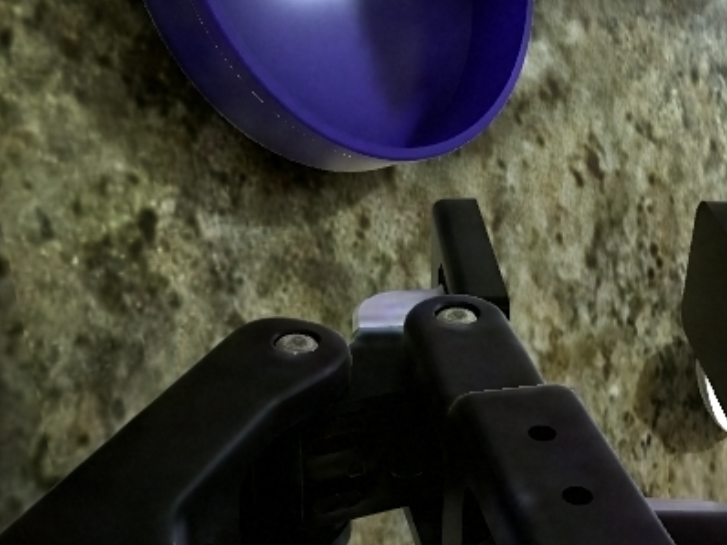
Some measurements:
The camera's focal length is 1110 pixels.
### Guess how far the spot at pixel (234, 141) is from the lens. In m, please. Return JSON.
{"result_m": 0.256}

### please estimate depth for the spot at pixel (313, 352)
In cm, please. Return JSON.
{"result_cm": 11.8}

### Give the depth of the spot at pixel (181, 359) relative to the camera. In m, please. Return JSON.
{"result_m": 0.240}

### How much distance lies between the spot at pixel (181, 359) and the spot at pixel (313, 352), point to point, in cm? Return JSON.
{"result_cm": 12.7}

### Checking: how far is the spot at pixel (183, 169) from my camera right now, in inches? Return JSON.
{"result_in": 9.7}

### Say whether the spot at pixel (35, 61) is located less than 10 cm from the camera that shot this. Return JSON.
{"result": false}

